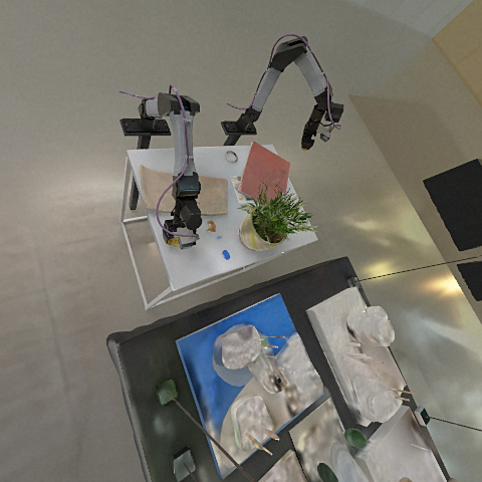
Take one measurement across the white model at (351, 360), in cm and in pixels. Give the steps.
True span ≈ 26.6 cm
Endpoints: (331, 370), (390, 344)
Span in pixels = √((390 − 331)² + (370 − 344)²) = 64 px
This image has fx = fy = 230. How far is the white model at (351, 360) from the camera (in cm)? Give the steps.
Distance = focal length × true span / span in pixels = 230 × 26.6 / 64 = 95.6 cm
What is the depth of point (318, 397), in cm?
91.3
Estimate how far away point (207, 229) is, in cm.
98.8
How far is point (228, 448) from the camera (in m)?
0.732
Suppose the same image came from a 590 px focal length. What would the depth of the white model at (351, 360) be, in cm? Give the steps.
Distance = focal length × true span / span in pixels = 590 × 26.6 / 64 = 245.2 cm
